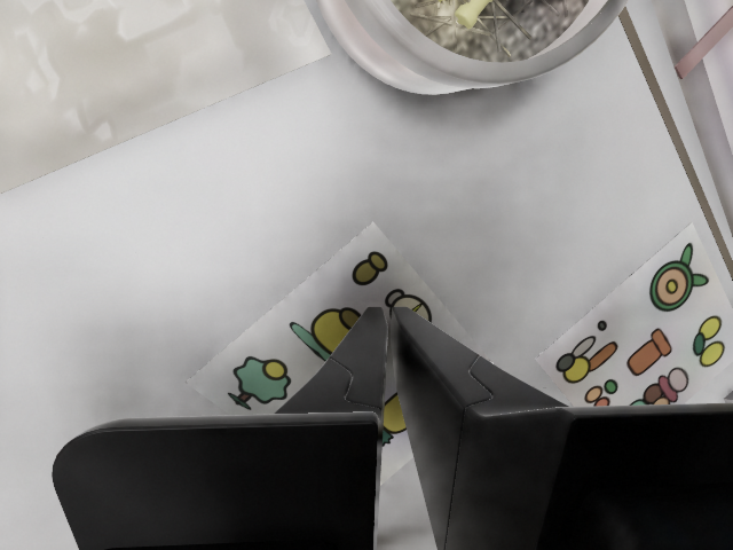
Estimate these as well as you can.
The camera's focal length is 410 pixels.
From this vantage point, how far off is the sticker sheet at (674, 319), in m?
Approximately 0.15m.
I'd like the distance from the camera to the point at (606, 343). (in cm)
The camera is 14cm from the point at (606, 343).
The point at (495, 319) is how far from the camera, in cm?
Roughly 13cm.
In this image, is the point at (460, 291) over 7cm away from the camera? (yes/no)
Yes
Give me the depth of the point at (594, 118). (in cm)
It's about 12cm away.
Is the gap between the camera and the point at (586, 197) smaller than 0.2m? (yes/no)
Yes
